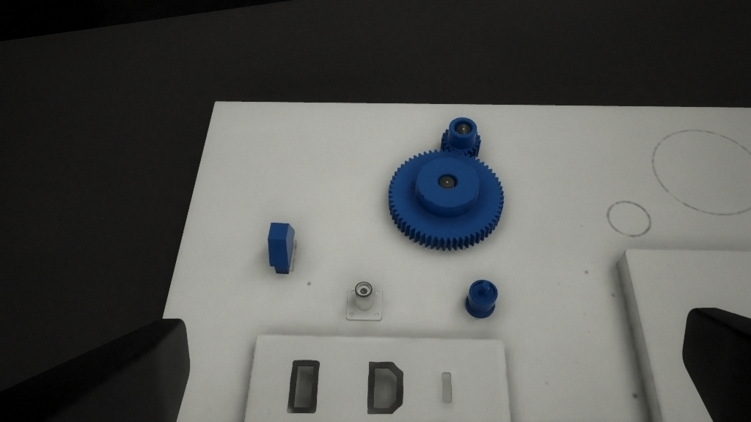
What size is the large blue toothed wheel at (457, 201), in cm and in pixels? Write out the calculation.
True size ≈ 6.2 cm
Edges: (388, 190), (502, 209)
Size in pixels = √((502 − 388)² + (209 − 190)²) = 116 px
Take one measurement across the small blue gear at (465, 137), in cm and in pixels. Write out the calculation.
True size ≈ 2.1 cm
Edges: (445, 132), (480, 141)
Size in pixels = √((480 − 445)² + (141 − 132)²) = 36 px
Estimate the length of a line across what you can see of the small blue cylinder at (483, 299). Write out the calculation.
True size ≈ 1.4 cm
Edges: (468, 294), (495, 303)
Size in pixels = √((495 − 468)² + (303 − 294)²) = 28 px
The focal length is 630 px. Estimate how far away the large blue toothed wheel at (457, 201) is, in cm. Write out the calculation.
Distance from the camera = focal length × true size ÷ size in pixels = 630 × 6.2 ÷ 116 = 33.7 cm
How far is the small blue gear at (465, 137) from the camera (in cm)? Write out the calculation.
Distance from the camera = focal length × true size ÷ size in pixels = 630 × 2.1 ÷ 36 = 36.8 cm
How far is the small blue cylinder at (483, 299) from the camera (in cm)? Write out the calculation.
Distance from the camera = focal length × true size ÷ size in pixels = 630 × 1.4 ÷ 28 = 31.5 cm
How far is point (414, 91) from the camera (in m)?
0.414
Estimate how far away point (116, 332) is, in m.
0.320
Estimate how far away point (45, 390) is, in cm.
7.5
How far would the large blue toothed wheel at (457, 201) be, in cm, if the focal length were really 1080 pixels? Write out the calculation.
Distance from the camera = focal length × true size ÷ size in pixels = 1080 × 6.2 ÷ 116 = 57.7 cm
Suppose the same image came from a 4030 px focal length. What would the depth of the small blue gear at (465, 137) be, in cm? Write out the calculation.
Distance from the camera = focal length × true size ÷ size in pixels = 4030 × 2.1 ÷ 36 = 235.1 cm
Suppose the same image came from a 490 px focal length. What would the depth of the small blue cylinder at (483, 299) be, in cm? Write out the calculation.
Distance from the camera = focal length × true size ÷ size in pixels = 490 × 1.4 ÷ 28 = 24.5 cm
